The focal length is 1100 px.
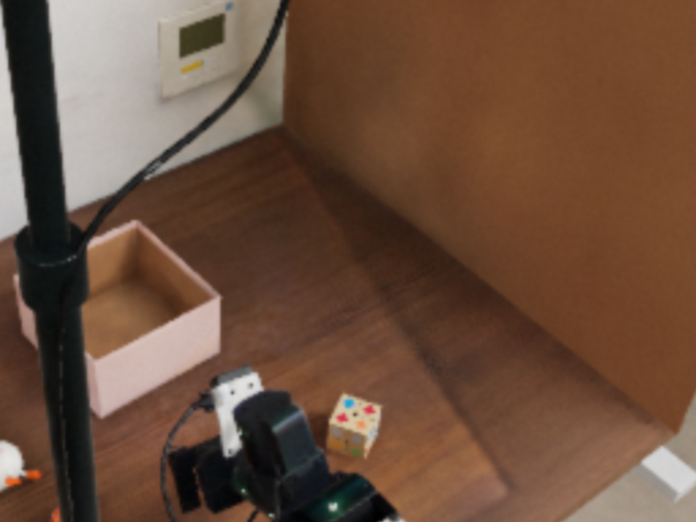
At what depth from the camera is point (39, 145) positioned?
0.45m

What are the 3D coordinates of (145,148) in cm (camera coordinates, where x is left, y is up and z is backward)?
(30.4, 16.8, -163.8)

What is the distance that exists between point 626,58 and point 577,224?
23.8 centimetres

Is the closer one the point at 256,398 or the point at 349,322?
the point at 256,398

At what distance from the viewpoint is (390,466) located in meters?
1.32

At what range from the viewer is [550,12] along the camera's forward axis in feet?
4.20

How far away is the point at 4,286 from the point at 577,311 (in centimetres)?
77.0

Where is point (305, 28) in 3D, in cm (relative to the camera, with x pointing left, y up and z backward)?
(6.4, 34.7, -165.7)

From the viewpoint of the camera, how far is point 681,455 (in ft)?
7.62

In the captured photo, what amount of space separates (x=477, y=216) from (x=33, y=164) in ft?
3.65

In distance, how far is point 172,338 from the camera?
133.6cm

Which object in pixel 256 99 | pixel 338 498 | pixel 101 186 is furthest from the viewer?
pixel 256 99

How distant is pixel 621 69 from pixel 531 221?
0.27 meters

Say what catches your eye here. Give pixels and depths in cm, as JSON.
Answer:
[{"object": "wooden puzzle cube", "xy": [346, 420], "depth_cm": 129.8}]

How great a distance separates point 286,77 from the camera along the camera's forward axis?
1749mm

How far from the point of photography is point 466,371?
1.44 metres

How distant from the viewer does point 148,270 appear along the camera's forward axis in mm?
1484

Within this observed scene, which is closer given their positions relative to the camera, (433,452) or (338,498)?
(338,498)
